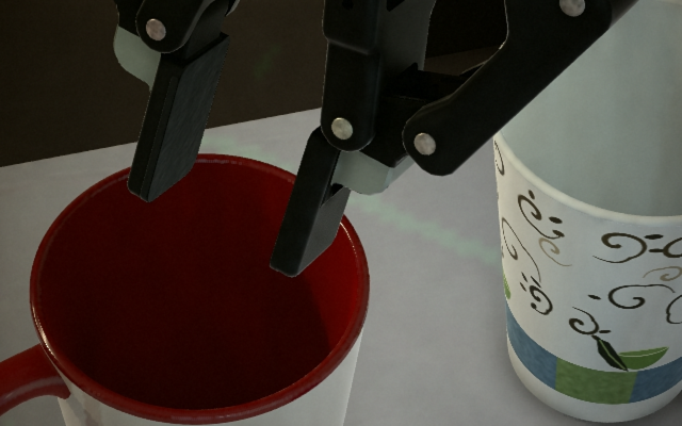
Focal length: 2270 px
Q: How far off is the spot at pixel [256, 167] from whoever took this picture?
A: 600 millimeters
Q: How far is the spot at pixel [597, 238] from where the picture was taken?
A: 600 millimeters
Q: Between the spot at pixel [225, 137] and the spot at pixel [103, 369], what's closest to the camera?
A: The spot at pixel [103, 369]
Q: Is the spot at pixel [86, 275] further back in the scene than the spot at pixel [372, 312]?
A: Nope
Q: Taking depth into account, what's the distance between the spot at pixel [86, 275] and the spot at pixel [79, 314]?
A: 11 millimeters
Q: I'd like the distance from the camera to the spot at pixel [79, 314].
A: 609 millimeters
